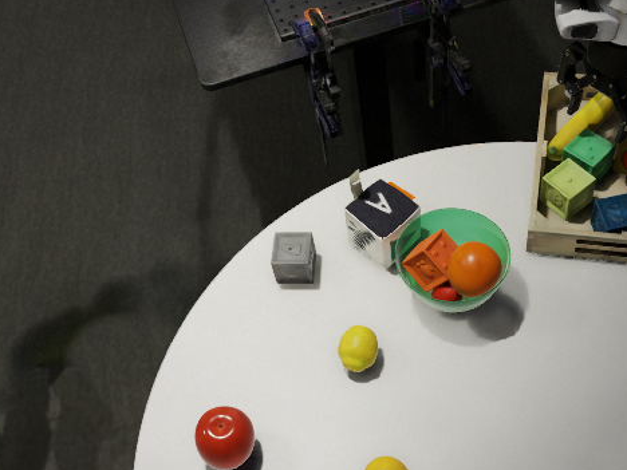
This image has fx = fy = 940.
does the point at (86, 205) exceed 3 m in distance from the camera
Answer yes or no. no
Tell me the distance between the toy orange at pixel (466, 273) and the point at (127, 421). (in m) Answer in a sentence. It comes to 1.14 m.
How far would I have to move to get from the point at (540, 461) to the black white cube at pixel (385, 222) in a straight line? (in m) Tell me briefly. Just about 0.38 m.
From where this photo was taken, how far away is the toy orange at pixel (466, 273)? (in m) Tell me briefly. Maybe 1.19 m.
